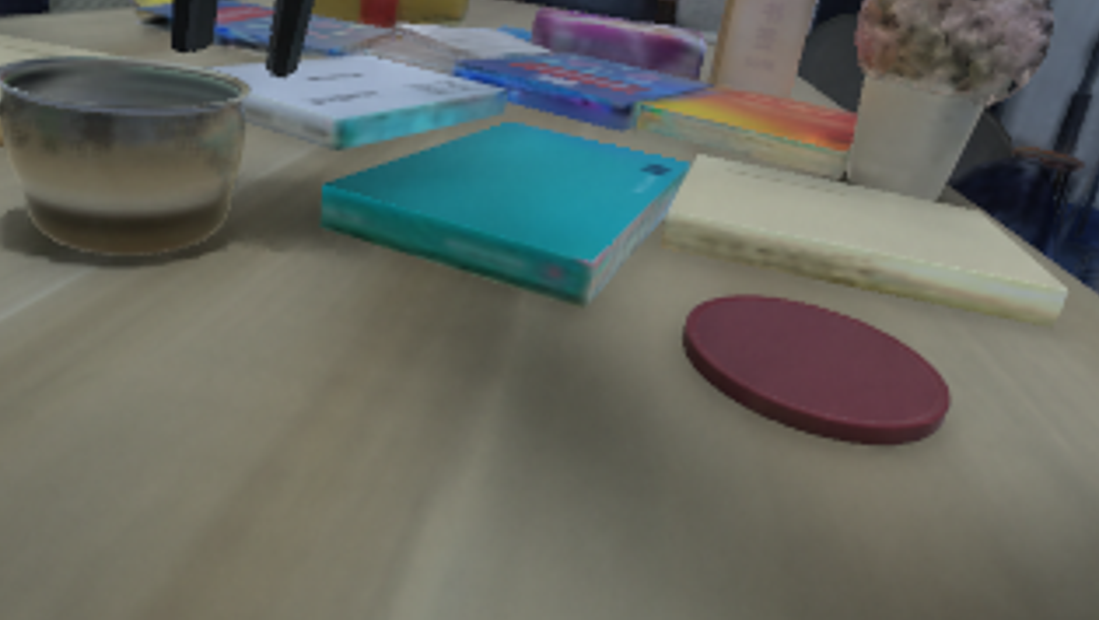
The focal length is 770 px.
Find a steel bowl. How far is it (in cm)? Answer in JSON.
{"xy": [148, 134], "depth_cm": 25.5}
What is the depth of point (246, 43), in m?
0.673
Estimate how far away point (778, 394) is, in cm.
24.5
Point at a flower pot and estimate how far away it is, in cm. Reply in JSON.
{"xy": [985, 40], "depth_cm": 47.9}
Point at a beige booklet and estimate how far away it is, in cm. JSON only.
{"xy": [785, 232], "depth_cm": 36.4}
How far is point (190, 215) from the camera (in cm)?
28.0
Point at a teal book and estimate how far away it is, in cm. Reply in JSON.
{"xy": [589, 215], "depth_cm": 34.2}
